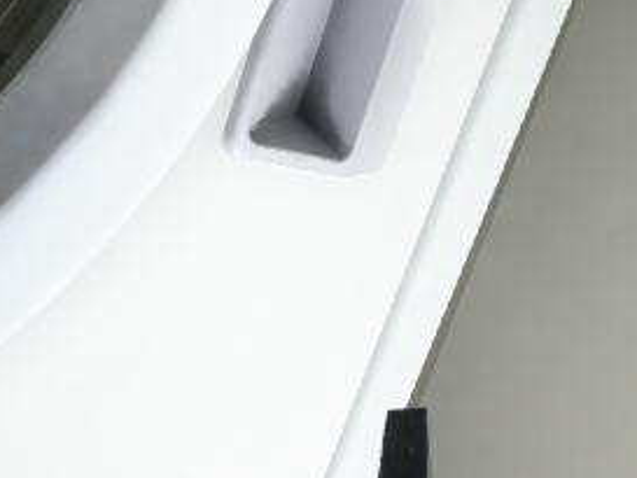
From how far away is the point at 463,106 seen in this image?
0.31m

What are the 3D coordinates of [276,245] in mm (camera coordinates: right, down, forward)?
(-10, 2, 261)

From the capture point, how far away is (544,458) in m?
0.90

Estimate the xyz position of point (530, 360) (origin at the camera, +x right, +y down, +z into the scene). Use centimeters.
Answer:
(19.8, 11.3, 90.7)

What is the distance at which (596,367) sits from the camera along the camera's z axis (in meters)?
0.87

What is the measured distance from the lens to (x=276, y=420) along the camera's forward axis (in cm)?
30.1

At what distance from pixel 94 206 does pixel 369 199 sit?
116mm

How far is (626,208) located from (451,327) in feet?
0.68

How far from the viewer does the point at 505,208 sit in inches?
36.27

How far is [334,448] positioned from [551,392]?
1.952ft

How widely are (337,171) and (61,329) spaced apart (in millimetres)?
80

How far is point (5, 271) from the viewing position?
6.96 inches

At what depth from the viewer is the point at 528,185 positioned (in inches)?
35.76

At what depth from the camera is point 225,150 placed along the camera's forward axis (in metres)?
0.23

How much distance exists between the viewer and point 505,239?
36.28 inches

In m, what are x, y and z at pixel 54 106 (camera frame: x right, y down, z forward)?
(-0.045, -0.022, 0.180)
